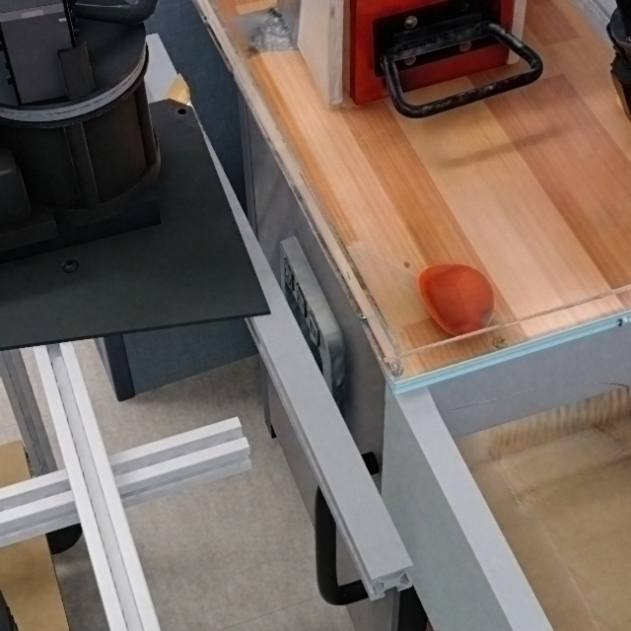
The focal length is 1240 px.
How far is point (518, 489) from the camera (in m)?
0.75
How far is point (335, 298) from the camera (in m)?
0.83
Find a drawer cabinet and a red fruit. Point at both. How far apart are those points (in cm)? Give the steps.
Drawer cabinet: at (311, 32), depth ≈ 80.9 cm
Red fruit: at (463, 313), depth ≈ 66.3 cm
Gap across the image ≈ 20.2 cm
Depth gap = 80.9 - 66.3 = 14.6 cm
Distance = √(gap across the image² + depth gap²) = √(20.2² + 14.6²) = 24.9 cm
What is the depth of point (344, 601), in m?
0.98
